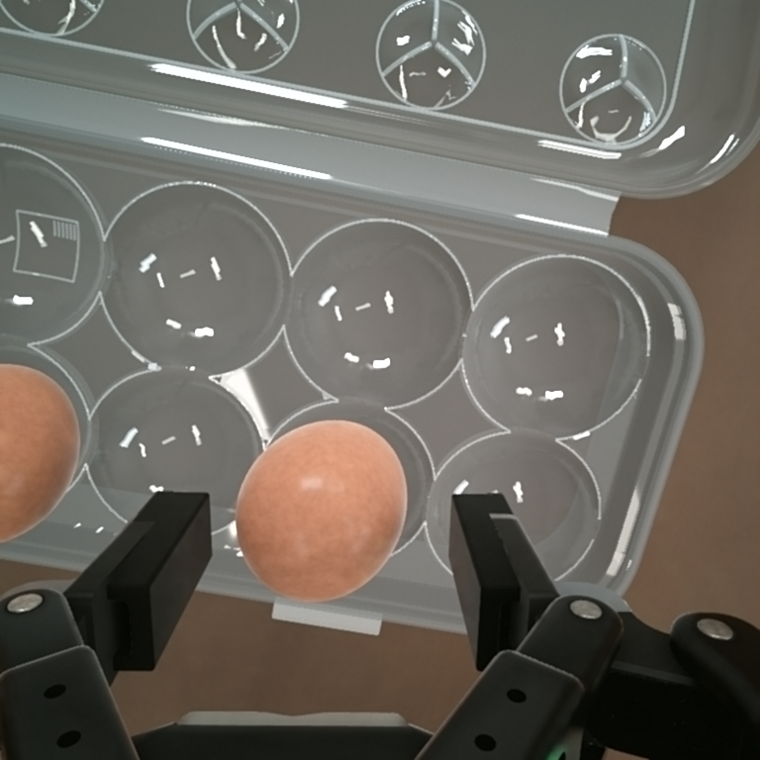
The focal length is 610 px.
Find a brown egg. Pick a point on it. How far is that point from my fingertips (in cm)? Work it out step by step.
Where the fingertips would meet: pixel (333, 510), depth ≈ 16.6 cm
Brown egg: pixel (325, 474), depth ≈ 13.4 cm
Ahead = object depth − fingertip depth = 13.4 − 16.6 = -3.2 cm
Right of the fingertips ≈ 0.1 cm
Down from the fingertips ≈ -1.5 cm
Distance = √(ahead² + right² + down²) = √((-3.2)² + 0.1² + (-1.5)²) = 3.5 cm
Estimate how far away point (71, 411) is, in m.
0.163
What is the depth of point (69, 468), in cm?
15.4
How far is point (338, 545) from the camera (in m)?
0.131
